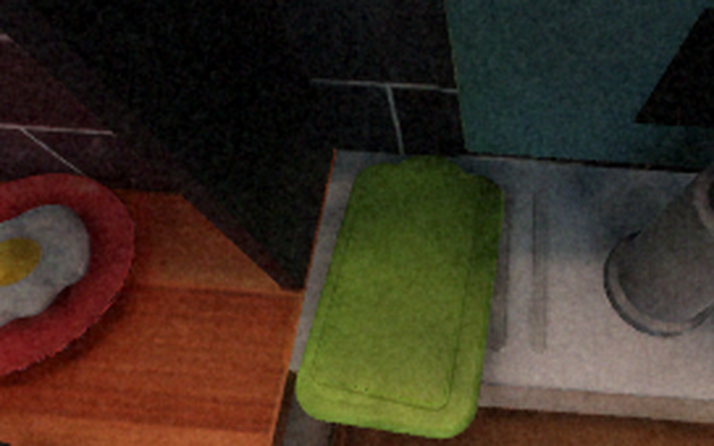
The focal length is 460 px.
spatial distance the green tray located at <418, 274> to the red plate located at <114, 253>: 13.6 centimeters
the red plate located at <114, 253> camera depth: 23.7 centimeters
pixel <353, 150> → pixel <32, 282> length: 14.8 centimeters
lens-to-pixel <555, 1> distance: 10.3 centimeters
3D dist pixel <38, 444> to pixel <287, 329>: 10.3 centimeters
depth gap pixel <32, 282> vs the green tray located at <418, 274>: 3.3 centimeters
